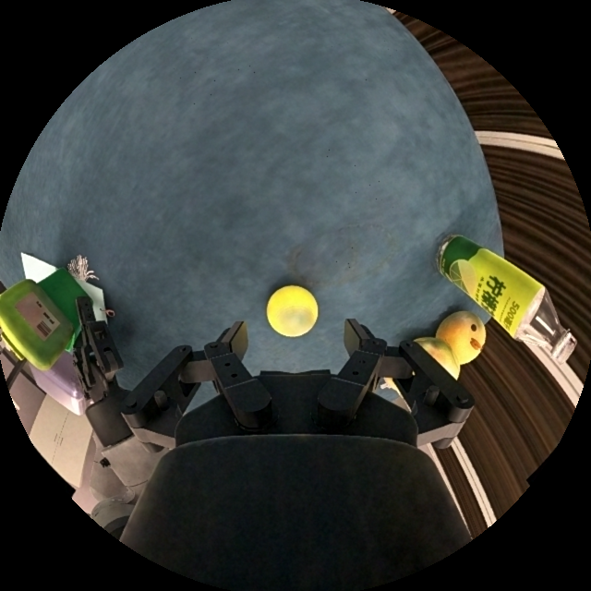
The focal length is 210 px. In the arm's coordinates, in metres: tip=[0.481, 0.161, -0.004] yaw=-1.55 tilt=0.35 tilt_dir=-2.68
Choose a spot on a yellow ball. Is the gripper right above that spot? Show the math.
Yellow ball: pixel (287, 312)
Where the gripper would land: (289, 305)
Error right in the picture ≈ -0.002 m
Error up in the picture ≈ -0.004 m
Picture right, in the arm's axes = (cos(yaw), sin(yaw)) = (cos(-1.55), sin(-1.55)) = (0.021, -1.000)
Picture up, in the arm's axes = (-sin(yaw), cos(yaw)) = (1.000, 0.021)
Move = error right × picture right + error up × picture up = -0.002 × (0.021, -1.000) + (-0.004) × (1.000, 0.021) = (-0.004, 0.002) m
Target = tip + move = (0.481, 0.161) + (-0.004, 0.002) = (0.477, 0.163) m
Length of the move = √((-0.004)² + 0.002²) = 0.004 m
Lined up (within 0.02 m)? 0.004 < 0.02, so yes
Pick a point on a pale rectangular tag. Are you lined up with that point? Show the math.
Pale rectangular tag: pixel (94, 293)
Where the gripper would land: (289, 305)
Error right in the picture ≈ -0.239 m
Error up in the picture ≈ 0.023 m
Picture right, in the arm's axes = (cos(yaw), sin(yaw)) = (cos(-1.55), sin(-1.55)) = (0.021, -1.000)
Picture up, in the arm's axes = (-sin(yaw), cos(yaw)) = (1.000, 0.021)
Move = error right × picture right + error up × picture up = -0.239 × (0.021, -1.000) + 0.023 × (1.000, 0.021) = (0.018, 0.239) m
Target = tip + move = (0.481, 0.161) + (0.018, 0.239) = (0.499, 0.400) m
Length of the move = √(0.018² + 0.239²) = 0.240 m
Lined up (within 0.02 m)? 0.240 ≥ 0.02, so no
